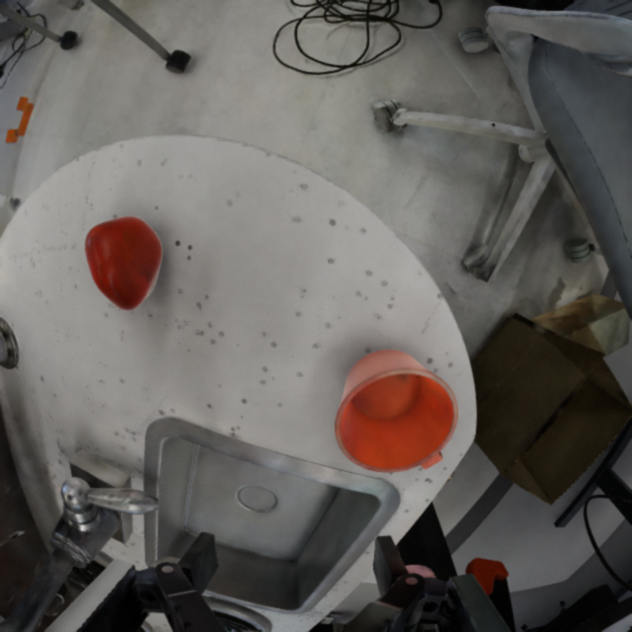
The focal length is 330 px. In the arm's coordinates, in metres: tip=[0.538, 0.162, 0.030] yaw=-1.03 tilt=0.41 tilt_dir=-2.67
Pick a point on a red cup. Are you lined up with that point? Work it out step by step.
Red cup: pixel (390, 388)
Where the gripper would land: (302, 477)
Gap right in the picture ≈ 0.051 m
Gap up in the picture ≈ 0.069 m
Picture right, in the arm's axes = (cos(yaw), sin(yaw)) = (cos(-1.03), sin(-1.03)) = (0.515, -0.857)
Picture up, in the arm's axes = (-sin(yaw), cos(yaw)) = (0.857, 0.515)
Move = gap right × picture right + gap up × picture up = 0.051 × (0.515, -0.857) + 0.069 × (0.857, 0.515) = (0.085, -0.008) m
Target = tip + move = (0.538, 0.162) + (0.085, -0.008) = (0.623, 0.154) m
Distance to move = √(0.085² + (-0.008)²) = 0.085 m
Lined up (within 0.02 m)? 0.085 ≥ 0.02, so no
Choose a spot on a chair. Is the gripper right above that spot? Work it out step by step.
Chair: pixel (586, 140)
Where the gripper would land: (302, 477)
Gap right in the picture ≈ 0.286 m
Gap up in the picture ≈ 0.270 m
Picture right, in the arm's axes = (cos(yaw), sin(yaw)) = (cos(-1.03), sin(-1.03)) = (0.515, -0.857)
Picture up, in the arm's axes = (-sin(yaw), cos(yaw)) = (0.857, 0.515)
Move = gap right × picture right + gap up × picture up = 0.286 × (0.515, -0.857) + 0.270 × (0.857, 0.515) = (0.379, -0.106) m
Target = tip + move = (0.538, 0.162) + (0.379, -0.106) = (0.917, 0.056) m
Distance to move = √(0.379² + (-0.106)²) = 0.394 m
Lined up (within 0.02 m)? 0.394 ≥ 0.02, so no
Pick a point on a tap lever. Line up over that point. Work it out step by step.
Tap lever: pixel (127, 503)
Where the gripper would land: (302, 477)
Gap right in the picture ≈ -0.121 m
Gap up in the picture ≈ -0.017 m
Picture right, in the arm's axes = (cos(yaw), sin(yaw)) = (cos(-1.03), sin(-1.03)) = (0.515, -0.857)
Picture up, in the arm's axes = (-sin(yaw), cos(yaw)) = (0.857, 0.515)
Move = gap right × picture right + gap up × picture up = -0.121 × (0.515, -0.857) + (-0.017) × (0.857, 0.515) = (-0.077, 0.095) m
Target = tip + move = (0.538, 0.162) + (-0.077, 0.095) = (0.461, 0.257) m
Distance to move = √((-0.077)² + 0.095²) = 0.122 m
Lined up to begin with (within 0.02 m)? 0.122 ≥ 0.02, so no
